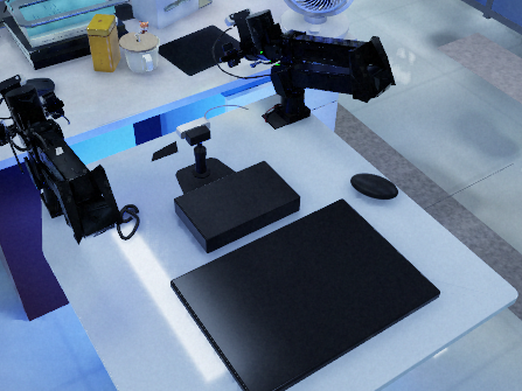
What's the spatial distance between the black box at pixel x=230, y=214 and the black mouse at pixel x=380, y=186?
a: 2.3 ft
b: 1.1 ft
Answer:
b: 1.1 ft
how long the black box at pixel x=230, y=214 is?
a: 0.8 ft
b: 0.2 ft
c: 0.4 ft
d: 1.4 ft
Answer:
a: 0.8 ft
